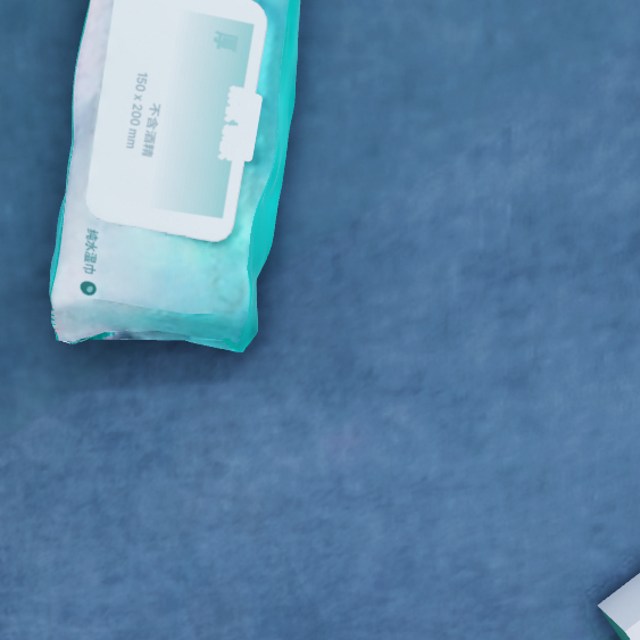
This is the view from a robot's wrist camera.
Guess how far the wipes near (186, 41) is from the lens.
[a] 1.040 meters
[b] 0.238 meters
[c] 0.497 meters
[b]
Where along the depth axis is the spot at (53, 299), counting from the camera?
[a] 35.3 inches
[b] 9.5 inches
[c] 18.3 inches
[b]
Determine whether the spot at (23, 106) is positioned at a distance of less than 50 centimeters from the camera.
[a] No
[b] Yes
[b]
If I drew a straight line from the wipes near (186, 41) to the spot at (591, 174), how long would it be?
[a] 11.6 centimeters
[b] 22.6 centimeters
[b]
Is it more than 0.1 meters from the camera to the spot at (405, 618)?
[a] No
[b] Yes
[b]
